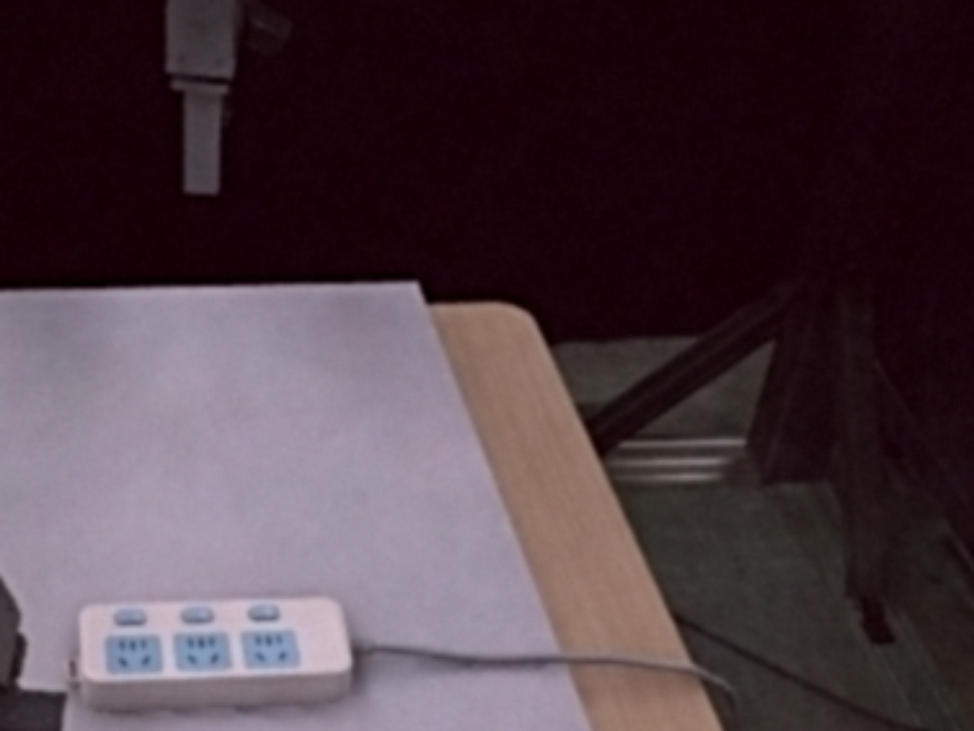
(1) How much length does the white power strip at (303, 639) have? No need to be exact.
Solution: Approx. 19 centimeters.
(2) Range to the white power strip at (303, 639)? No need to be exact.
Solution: Approx. 116 centimeters.
